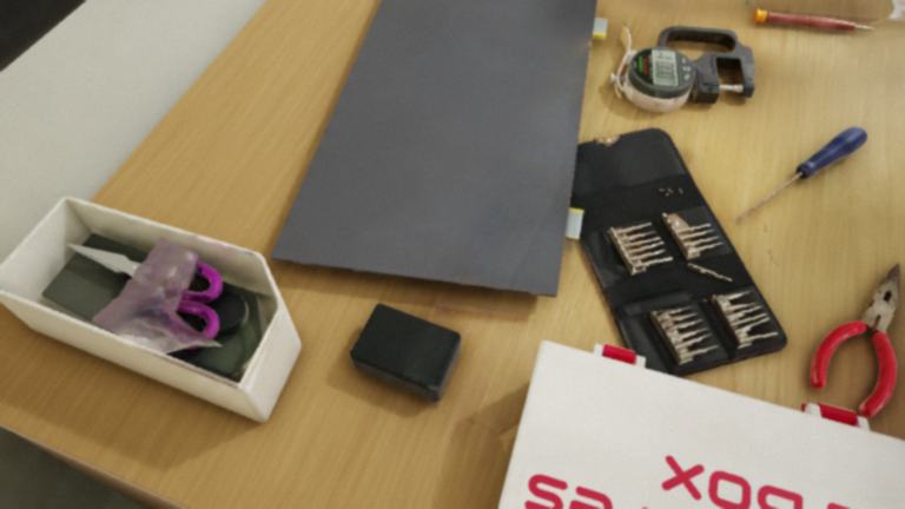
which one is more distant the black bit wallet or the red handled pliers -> the black bit wallet
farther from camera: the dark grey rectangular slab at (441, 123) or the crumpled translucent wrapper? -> the dark grey rectangular slab
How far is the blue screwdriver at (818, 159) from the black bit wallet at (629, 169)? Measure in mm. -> 146 millimetres
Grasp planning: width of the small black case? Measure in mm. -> 63 millimetres
